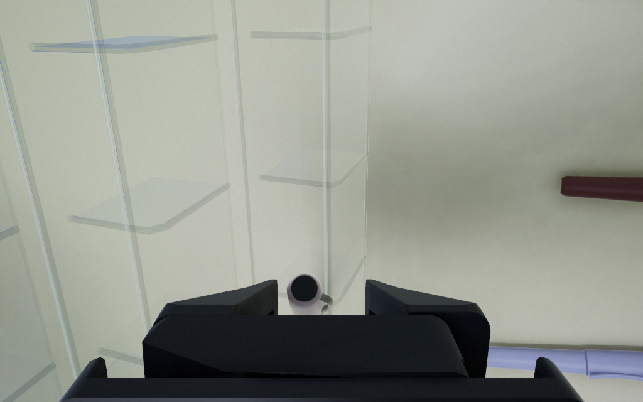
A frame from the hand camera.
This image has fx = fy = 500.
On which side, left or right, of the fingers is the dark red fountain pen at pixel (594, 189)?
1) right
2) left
1) right
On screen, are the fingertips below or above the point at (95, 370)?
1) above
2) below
1) above
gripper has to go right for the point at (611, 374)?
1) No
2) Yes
2) Yes
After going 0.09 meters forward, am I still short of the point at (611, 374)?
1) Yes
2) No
2) No
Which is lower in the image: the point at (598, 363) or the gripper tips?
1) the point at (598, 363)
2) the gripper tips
1) the point at (598, 363)
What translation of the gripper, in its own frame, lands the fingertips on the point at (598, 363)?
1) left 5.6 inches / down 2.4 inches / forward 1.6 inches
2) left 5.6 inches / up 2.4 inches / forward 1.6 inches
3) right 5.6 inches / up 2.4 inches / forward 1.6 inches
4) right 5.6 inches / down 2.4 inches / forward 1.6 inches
4) right 5.6 inches / down 2.4 inches / forward 1.6 inches
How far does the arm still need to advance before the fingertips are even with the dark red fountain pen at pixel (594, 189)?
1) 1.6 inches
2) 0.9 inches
1) 1.6 inches
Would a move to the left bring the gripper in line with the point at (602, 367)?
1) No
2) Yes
1) No
